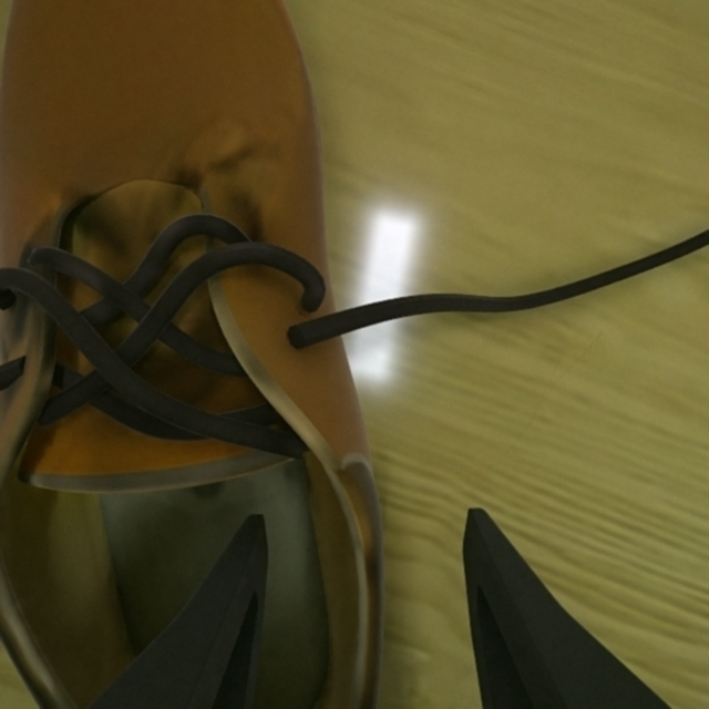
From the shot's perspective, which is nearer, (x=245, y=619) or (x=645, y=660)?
(x=245, y=619)

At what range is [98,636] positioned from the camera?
160mm

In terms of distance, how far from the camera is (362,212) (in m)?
0.198

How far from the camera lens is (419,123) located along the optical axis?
0.199 metres

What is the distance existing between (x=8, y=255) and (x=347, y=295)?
10.1 centimetres

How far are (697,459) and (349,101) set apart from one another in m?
0.179

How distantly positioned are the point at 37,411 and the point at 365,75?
0.507 feet

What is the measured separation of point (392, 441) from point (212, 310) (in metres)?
0.097

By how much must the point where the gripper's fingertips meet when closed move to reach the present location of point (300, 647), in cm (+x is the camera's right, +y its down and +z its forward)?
(-1.9, 5.4, 5.7)

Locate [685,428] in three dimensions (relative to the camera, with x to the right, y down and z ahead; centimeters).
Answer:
(12.1, 2.7, 21.0)

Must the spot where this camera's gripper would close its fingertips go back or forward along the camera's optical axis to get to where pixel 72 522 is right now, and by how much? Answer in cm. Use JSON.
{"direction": "forward", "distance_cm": 3.6}

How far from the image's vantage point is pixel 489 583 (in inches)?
4.07

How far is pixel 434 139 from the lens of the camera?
20.0cm

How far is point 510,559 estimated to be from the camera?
10.1cm

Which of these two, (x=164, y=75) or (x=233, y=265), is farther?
(x=164, y=75)

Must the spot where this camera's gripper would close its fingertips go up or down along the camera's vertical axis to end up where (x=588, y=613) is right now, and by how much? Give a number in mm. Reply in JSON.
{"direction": "down", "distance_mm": 55}

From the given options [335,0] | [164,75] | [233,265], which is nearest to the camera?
[233,265]

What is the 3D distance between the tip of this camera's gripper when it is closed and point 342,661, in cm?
6.2

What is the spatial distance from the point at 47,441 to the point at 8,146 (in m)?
0.079

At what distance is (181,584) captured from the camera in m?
0.180

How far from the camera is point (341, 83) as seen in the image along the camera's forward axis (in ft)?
0.645

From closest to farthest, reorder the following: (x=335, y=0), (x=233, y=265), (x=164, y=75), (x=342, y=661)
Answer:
1. (x=233, y=265)
2. (x=164, y=75)
3. (x=342, y=661)
4. (x=335, y=0)

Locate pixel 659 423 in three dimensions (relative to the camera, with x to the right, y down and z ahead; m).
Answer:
(0.111, 0.025, 0.209)

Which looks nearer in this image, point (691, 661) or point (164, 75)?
point (164, 75)

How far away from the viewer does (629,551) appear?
0.686 feet

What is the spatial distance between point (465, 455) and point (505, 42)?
14.5 centimetres

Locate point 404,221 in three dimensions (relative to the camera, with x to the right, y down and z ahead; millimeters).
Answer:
(17, -46, 200)
